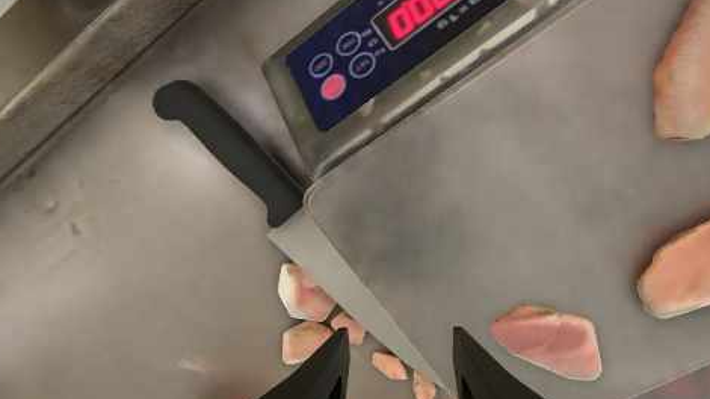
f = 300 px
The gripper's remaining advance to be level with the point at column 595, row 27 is 34 mm.
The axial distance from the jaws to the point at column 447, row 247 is 33 mm.
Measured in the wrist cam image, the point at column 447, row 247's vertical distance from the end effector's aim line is 21 mm up.
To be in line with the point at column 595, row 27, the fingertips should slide 70 mm to the right.
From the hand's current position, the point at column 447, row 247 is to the right.
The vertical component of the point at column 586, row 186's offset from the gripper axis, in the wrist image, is 49 mm up.
